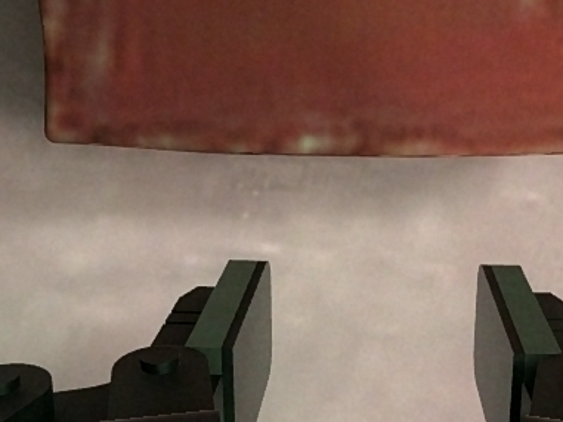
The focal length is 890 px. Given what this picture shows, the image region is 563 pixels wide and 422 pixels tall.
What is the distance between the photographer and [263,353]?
0.499 feet

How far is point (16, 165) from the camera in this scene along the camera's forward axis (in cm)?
21.2

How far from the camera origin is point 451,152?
166 millimetres

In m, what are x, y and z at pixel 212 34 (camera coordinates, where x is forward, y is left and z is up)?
(0.158, 0.012, 0.031)

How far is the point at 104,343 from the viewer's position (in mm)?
221

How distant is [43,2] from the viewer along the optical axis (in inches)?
6.12

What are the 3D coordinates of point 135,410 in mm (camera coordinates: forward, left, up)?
(105, 17, -23)

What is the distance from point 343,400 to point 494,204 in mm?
63

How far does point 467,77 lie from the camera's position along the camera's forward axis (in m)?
0.164

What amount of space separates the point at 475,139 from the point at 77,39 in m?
0.074

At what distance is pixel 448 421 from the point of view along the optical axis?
232 mm

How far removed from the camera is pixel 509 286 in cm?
14.0

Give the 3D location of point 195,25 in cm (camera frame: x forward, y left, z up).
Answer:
(15.8, 1.5, 3.3)

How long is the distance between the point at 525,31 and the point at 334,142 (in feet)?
0.136

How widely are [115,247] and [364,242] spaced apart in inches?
2.37

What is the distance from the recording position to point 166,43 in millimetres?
158

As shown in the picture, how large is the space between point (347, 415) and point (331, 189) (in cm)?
5.9
